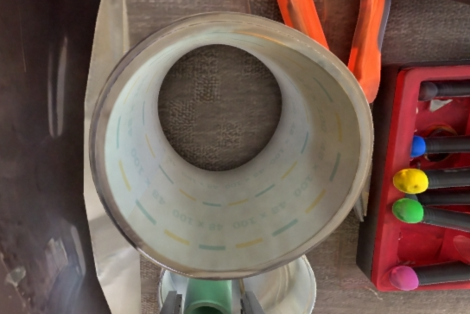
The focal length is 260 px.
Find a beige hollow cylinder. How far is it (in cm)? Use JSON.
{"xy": [299, 191], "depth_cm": 10.7}
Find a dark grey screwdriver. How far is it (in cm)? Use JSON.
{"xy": [432, 89], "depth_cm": 13.3}
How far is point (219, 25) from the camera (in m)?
0.071
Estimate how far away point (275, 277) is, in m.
0.180
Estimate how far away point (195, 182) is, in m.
0.138
